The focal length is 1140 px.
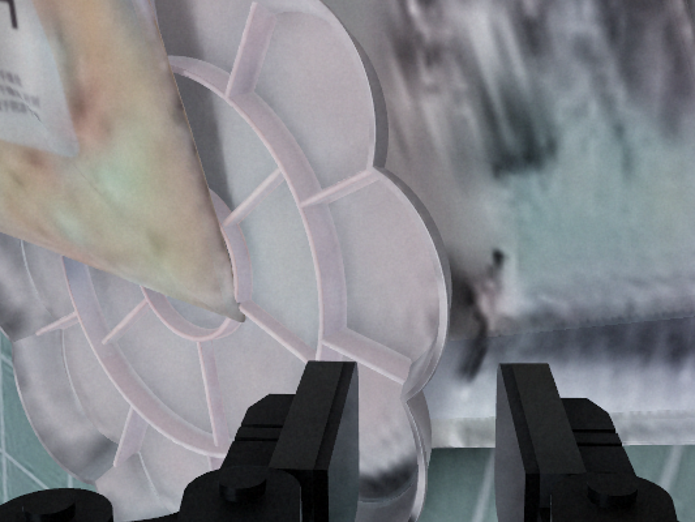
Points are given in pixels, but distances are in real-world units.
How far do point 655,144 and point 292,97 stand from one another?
0.08 meters

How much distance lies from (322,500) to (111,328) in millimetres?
206

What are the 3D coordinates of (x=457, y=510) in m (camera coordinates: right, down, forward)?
(0.027, 0.061, 0.280)

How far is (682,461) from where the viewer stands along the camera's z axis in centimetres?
23.1

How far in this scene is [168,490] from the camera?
1.053 feet

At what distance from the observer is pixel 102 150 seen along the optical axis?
26.8 cm

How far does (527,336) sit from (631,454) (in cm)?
3.3

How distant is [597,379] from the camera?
22.3 cm

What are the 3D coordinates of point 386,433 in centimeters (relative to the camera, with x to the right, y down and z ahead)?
(0.9, 3.9, 25.7)

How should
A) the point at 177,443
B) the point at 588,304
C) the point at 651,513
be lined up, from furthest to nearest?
the point at 177,443 → the point at 588,304 → the point at 651,513

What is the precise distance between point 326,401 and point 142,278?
0.15 metres

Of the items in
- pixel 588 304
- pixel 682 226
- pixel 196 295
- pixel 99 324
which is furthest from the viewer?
pixel 99 324

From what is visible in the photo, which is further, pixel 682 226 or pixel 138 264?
pixel 138 264

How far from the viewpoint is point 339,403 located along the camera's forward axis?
141 millimetres

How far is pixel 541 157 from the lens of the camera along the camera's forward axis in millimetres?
224

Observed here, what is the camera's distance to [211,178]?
27.5cm

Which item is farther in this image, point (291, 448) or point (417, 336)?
point (417, 336)

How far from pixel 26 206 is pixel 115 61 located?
0.06 metres

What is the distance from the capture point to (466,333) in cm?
25.3

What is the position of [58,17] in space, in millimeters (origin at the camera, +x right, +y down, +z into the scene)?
(-66, -56, 260)

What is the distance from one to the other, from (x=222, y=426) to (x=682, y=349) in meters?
0.13

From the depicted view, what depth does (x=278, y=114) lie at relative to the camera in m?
0.26

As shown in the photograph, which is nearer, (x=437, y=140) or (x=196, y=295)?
(x=437, y=140)
